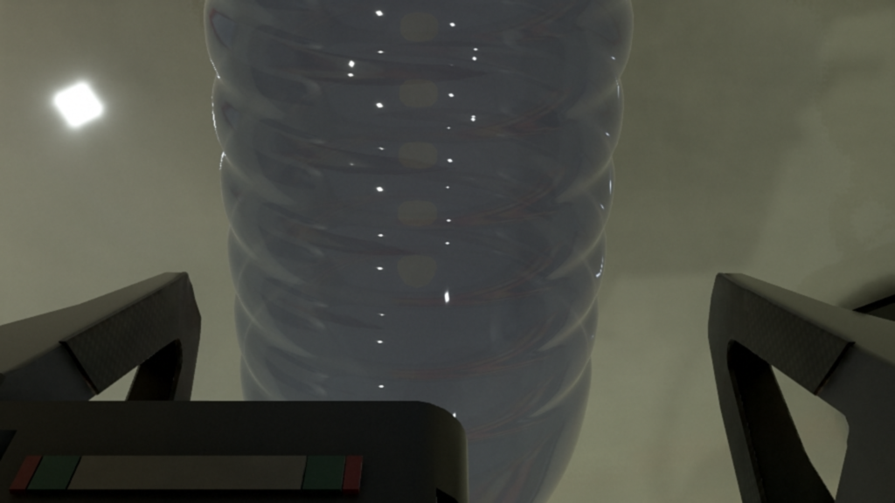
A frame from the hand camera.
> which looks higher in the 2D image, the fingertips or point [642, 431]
the fingertips
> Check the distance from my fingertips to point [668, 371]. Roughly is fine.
12 cm
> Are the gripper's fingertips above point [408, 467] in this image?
yes
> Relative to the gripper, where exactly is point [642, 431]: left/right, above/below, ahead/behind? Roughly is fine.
5 cm to the right / 9 cm down / 8 cm forward
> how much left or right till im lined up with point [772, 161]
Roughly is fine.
8 cm to the right
